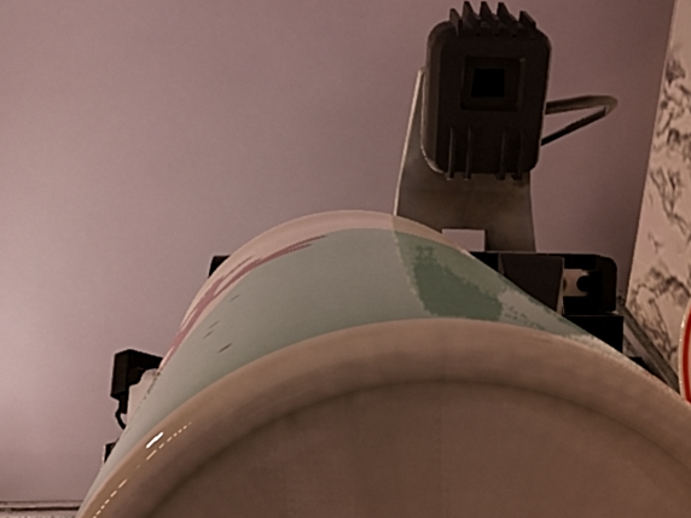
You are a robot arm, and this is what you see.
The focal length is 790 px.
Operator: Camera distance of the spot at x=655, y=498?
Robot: around 2.6 in
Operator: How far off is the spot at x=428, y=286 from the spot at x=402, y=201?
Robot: around 7.8 in
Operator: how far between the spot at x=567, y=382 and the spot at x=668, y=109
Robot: around 26.4 in
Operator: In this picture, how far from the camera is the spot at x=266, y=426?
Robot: around 2.6 in
